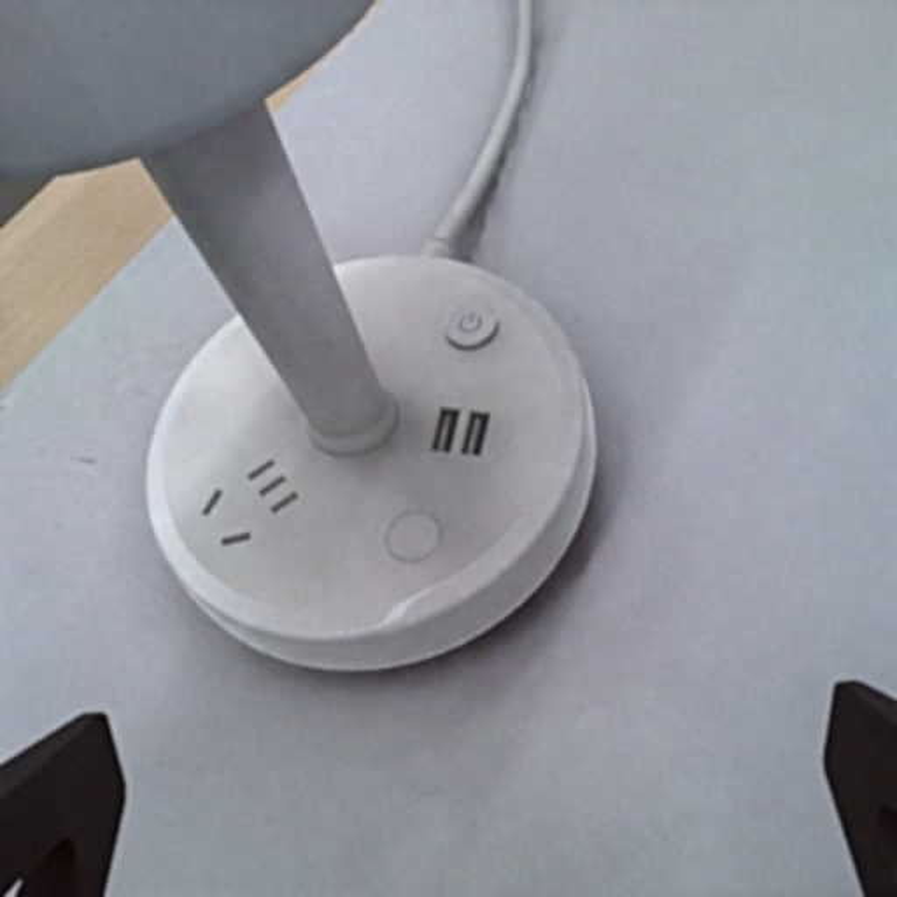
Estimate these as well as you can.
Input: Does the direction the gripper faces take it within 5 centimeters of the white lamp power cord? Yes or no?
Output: Yes.
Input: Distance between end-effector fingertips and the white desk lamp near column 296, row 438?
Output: ~13.3 centimeters.
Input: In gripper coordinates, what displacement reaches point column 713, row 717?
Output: 5.8 centimeters right, then 6.2 centimeters down, then 7.2 centimeters forward.
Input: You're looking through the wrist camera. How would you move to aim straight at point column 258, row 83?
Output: 2.6 centimeters left, then 7.5 centimeters up.
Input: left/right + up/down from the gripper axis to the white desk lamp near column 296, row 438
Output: 4.2 centimeters left, then 1.6 centimeters down.
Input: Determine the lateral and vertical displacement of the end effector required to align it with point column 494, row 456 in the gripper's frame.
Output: 0.9 centimeters right, then 1.3 centimeters down.
